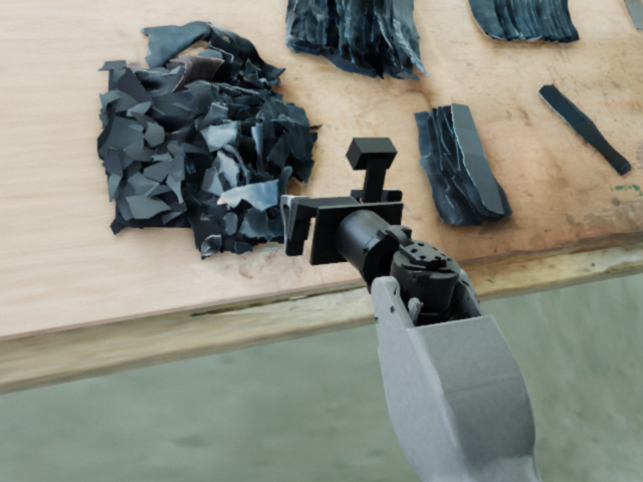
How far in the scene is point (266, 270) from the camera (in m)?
0.898

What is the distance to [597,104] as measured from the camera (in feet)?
3.926

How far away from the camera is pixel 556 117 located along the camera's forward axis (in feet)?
3.794

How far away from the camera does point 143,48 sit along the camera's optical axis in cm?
99.0

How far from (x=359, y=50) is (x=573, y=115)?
409 millimetres

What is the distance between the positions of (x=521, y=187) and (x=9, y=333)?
0.780 metres

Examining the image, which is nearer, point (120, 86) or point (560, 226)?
point (120, 86)

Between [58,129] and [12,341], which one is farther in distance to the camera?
[58,129]

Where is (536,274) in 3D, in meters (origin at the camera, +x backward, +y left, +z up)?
(-1.031, -0.335, -0.053)

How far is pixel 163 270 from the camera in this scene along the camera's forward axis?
0.860 metres

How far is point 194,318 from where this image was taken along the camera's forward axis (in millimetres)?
861

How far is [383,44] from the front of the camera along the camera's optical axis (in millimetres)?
1068

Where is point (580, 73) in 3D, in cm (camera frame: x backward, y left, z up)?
(-121.8, -47.8, 30.9)

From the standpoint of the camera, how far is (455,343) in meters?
0.550

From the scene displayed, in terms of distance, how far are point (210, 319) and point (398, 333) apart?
14.58 inches

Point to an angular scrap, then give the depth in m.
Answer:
(224,132), 0.898 m

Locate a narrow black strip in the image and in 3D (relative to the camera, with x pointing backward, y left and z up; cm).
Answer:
[564,110], at (-116.1, -42.7, 22.9)

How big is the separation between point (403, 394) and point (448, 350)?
57 mm

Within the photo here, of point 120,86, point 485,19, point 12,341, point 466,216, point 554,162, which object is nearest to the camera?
point 12,341
